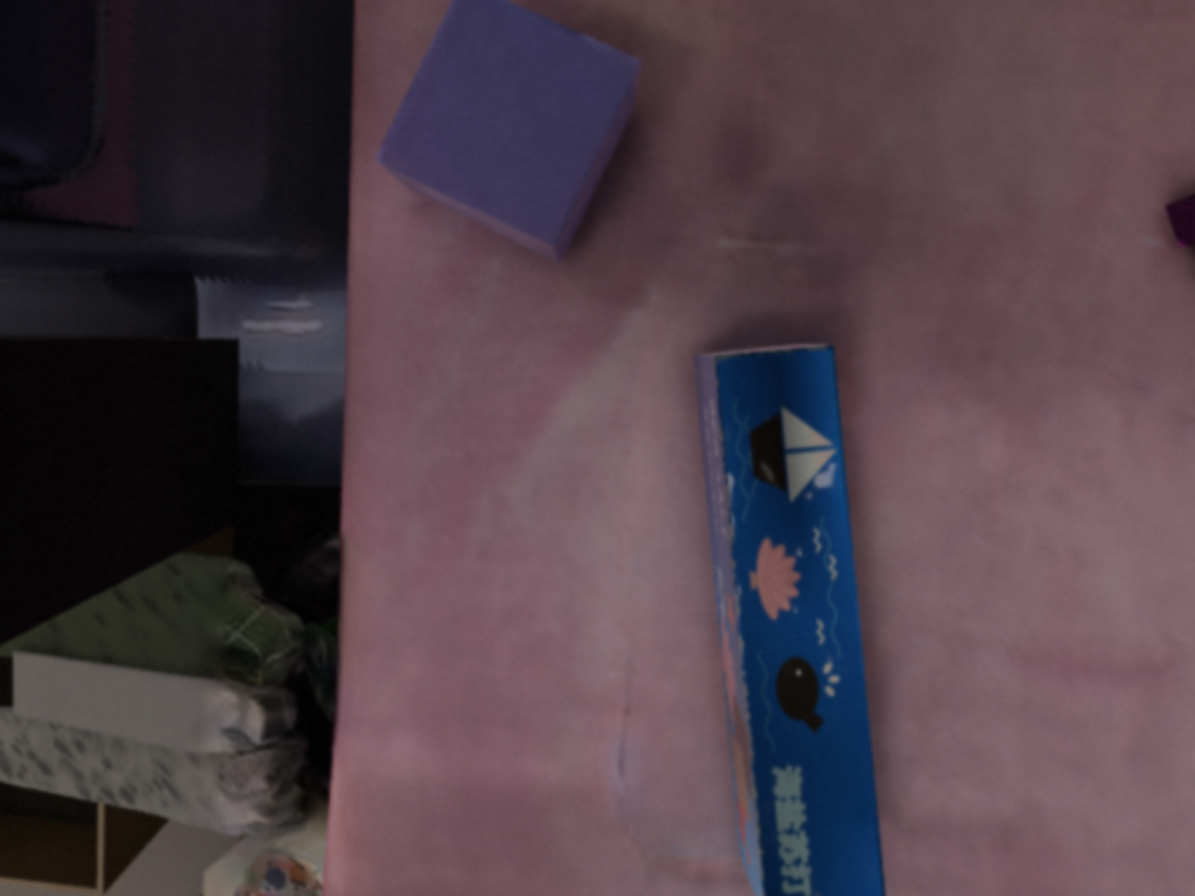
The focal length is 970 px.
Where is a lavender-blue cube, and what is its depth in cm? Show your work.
Position in the image: (534, 129)
Edges: (464, 216), (557, 22)
Apparent span = sqrt((557 - 464)**2 + (216 - 22)**2) = 215 px
True span ~ 7.6 cm
Distance from the camera = focal length * true span / apparent span = 970 * 7.6 / 215 = 34.3 cm
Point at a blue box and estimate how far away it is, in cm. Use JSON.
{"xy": [791, 479], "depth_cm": 35.2}
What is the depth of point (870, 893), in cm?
35.5
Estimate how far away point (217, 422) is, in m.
0.702
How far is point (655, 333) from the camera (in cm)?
40.5
